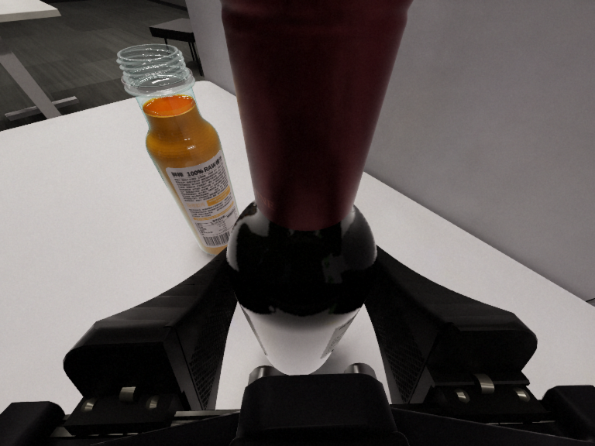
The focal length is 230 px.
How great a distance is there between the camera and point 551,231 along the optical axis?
0.23m

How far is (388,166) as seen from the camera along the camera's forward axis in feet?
1.09

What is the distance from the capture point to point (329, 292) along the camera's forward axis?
0.07 meters

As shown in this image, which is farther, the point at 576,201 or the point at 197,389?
the point at 576,201

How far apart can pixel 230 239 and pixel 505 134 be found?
0.28 meters

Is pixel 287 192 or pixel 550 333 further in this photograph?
pixel 550 333

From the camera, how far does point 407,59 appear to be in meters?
0.24

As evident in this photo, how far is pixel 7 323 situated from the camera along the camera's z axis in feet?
0.68

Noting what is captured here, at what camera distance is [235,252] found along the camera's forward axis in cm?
7.6

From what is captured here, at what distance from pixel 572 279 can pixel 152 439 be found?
1.234 ft

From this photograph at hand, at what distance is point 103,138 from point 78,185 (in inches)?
5.08

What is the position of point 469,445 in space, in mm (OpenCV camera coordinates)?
(28, 37, 37)

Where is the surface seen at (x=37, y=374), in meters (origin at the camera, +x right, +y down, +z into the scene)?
(-0.213, 0.124, 0.185)

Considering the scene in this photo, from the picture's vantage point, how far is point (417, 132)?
27.8 centimetres

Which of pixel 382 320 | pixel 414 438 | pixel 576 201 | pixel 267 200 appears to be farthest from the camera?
pixel 576 201

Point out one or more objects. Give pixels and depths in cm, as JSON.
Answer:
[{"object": "dark red wine bottle", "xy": [307, 71], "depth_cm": 3.1}, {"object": "orange juice bottle", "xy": [204, 189], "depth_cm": 18.4}]

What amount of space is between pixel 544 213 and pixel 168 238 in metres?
0.41

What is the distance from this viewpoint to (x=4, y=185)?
0.32 meters
